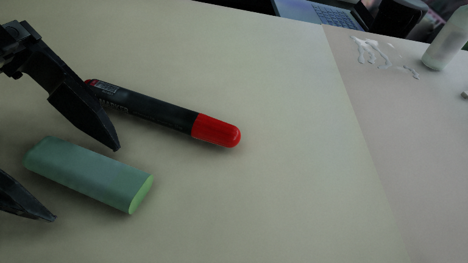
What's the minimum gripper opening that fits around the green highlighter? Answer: 2.5 cm
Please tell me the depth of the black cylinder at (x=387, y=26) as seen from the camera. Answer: 49.1 cm
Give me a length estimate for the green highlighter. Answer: 7.4 cm
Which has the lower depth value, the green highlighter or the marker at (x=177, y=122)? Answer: the green highlighter
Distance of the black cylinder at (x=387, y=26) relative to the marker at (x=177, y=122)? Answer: 47.0 cm
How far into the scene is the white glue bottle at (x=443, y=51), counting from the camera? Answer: 34.5 cm
